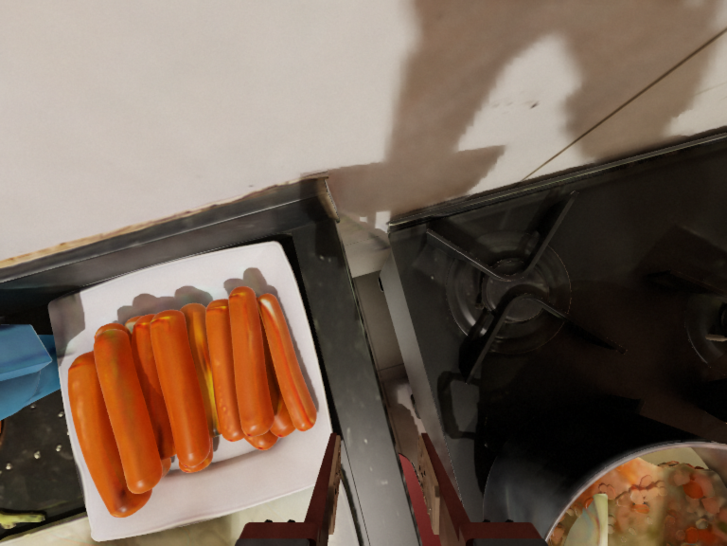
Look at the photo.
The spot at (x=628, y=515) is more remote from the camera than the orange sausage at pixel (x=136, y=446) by 7.1 cm.
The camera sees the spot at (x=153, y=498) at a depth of 25.9 cm.
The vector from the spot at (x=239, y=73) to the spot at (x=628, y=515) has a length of 47.4 cm.
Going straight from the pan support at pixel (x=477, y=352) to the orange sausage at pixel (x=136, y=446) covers 32.7 cm.
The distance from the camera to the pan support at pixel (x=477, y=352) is 33.9 cm.
